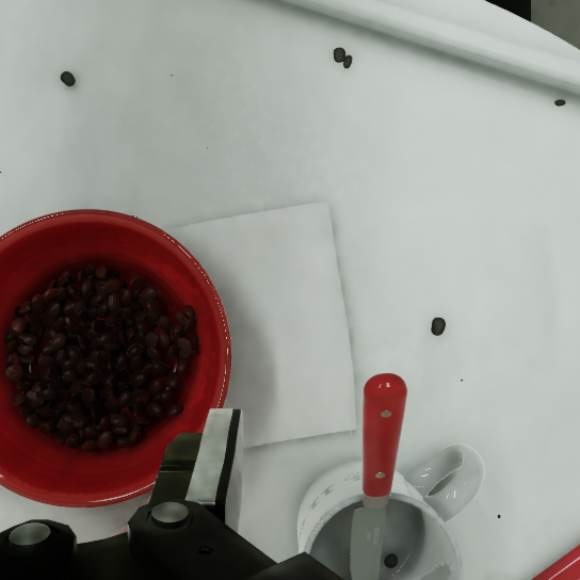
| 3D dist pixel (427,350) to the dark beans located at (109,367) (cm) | 19.6 |
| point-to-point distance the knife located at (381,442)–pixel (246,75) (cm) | 26.8 |
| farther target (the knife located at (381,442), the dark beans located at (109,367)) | dark beans |
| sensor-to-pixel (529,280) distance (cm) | 47.7 |
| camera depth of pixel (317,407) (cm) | 46.6 |
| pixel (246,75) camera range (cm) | 48.3 |
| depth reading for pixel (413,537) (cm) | 46.0 |
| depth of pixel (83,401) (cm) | 46.3 |
